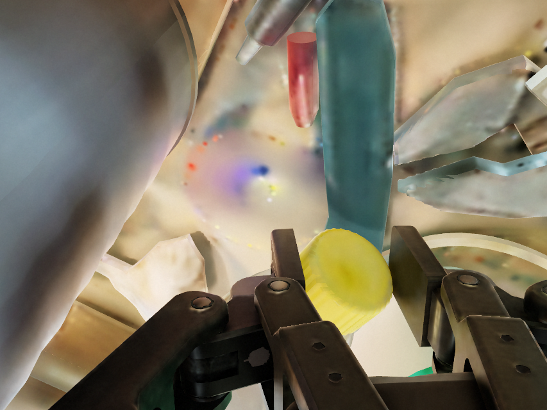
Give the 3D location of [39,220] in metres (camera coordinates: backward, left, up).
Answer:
(-0.091, 0.041, -0.003)

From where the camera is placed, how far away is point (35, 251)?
91 millimetres

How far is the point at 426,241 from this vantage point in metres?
0.201

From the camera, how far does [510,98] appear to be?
15.6 cm

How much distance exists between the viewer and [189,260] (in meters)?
0.224

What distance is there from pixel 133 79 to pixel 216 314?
2.30 inches

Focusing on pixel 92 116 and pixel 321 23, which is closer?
pixel 92 116

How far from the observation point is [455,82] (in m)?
0.160

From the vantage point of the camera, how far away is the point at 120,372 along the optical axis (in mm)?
94

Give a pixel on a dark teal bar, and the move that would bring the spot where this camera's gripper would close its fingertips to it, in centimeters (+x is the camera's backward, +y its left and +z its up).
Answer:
[364,97], offset (0.8, -0.7, 5.0)

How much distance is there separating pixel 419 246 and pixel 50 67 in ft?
0.347

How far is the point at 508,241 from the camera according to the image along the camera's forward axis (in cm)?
19.6

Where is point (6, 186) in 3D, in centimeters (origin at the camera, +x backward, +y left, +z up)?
(-8.5, 4.4, 0.3)

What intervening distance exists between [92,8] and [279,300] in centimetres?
7.8

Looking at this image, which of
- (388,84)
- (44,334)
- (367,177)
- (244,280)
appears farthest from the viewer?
(367,177)

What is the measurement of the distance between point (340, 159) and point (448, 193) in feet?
0.123

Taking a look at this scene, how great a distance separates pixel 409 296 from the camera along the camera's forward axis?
0.149 m

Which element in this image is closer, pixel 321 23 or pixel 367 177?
pixel 321 23
